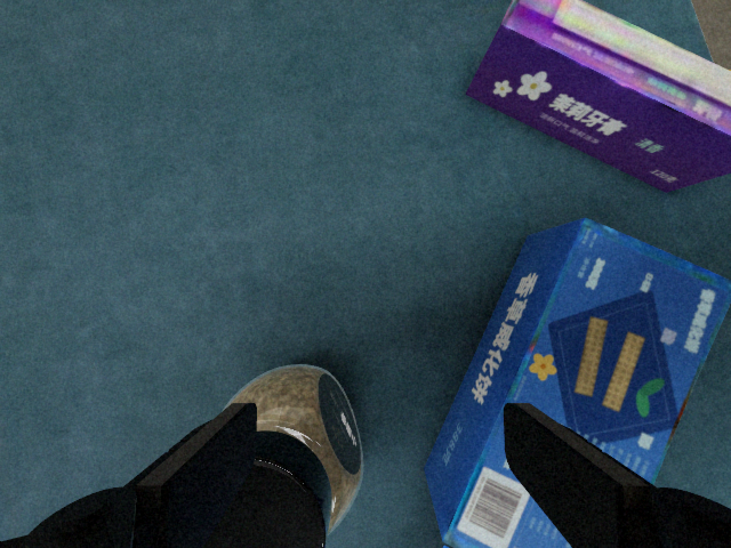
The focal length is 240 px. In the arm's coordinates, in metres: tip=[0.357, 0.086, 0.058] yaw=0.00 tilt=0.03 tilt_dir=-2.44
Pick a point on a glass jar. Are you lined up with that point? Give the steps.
Glass jar: at (334, 440)
Where the gripper would land: (374, 345)
Offset right in the image ≈ -0.024 m
Offset up in the image ≈ -0.037 m
Image right, in the arm's axes = (cos(yaw), sin(yaw)) = (cos(0.00), sin(0.00)) = (1.000, 0.000)
Image up, in the arm's axes = (-sin(yaw), cos(yaw)) = (0.000, 1.000)
Move = offset right · image right + offset up · image up = -0.024 · (1.000, 0.000) + (-0.037) · (0.000, 1.000) = (-0.024, -0.037) m
Target = tip + move = (0.357, 0.086) + (-0.024, -0.037) = (0.333, 0.049) m
Length of the move = √((-0.024)² + (-0.037)²) = 0.044 m
Lined up (within 0.02 m)? 0.044 ≥ 0.02, so no
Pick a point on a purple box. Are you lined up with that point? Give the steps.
Purple box: at (537, 67)
Where the gripper would land: (374, 345)
Offset right in the image ≈ 0.111 m
Offset up in the image ≈ 0.198 m
Image right, in the arm's axes = (cos(yaw), sin(yaw)) = (cos(0.00), sin(0.00)) = (1.000, 0.000)
Image up, in the arm's axes = (-sin(yaw), cos(yaw)) = (0.000, 1.000)
Move = offset right · image right + offset up · image up = 0.111 · (1.000, 0.000) + 0.198 · (0.000, 1.000) = (0.111, 0.198) m
Target = tip + move = (0.357, 0.086) + (0.111, 0.198) = (0.468, 0.284) m
Length of the move = √(0.111² + 0.198²) = 0.227 m
Lined up (within 0.02 m)? 0.227 ≥ 0.02, so no
